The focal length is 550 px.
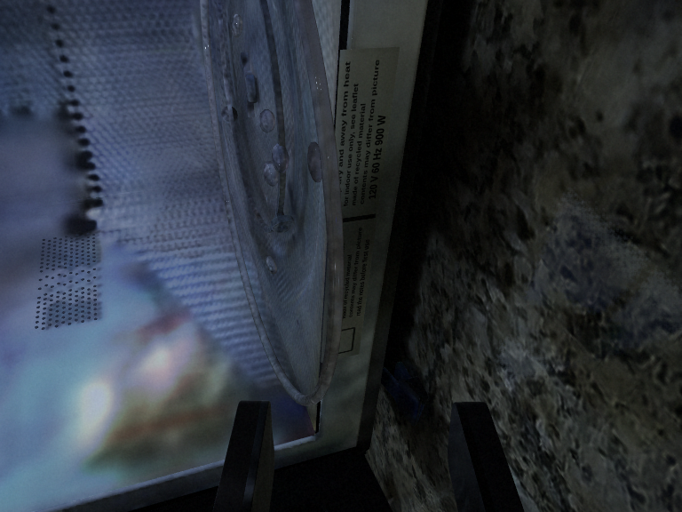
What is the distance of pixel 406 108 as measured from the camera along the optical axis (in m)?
0.197

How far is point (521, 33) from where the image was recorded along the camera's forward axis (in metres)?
0.177

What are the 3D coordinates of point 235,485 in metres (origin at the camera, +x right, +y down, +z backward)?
(-0.020, 0.044, -0.104)

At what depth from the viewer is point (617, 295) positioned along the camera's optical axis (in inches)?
6.21

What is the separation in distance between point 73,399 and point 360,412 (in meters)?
0.180

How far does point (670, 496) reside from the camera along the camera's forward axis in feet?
0.499

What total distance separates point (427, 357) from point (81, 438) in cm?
20.8

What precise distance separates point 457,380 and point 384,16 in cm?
17.1

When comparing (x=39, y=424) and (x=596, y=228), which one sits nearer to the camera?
(x=596, y=228)

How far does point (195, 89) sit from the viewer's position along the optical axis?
466mm

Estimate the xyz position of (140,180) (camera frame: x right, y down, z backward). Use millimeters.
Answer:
(-185, -69, -503)

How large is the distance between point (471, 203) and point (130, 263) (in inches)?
12.19

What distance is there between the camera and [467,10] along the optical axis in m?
0.204

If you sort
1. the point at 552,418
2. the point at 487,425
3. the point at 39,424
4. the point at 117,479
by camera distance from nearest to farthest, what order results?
the point at 487,425 < the point at 552,418 < the point at 117,479 < the point at 39,424

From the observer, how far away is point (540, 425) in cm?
20.6

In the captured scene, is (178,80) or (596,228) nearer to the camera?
(596,228)

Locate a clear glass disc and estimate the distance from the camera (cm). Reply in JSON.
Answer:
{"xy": [297, 284], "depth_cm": 27.3}

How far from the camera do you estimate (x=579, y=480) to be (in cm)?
19.0
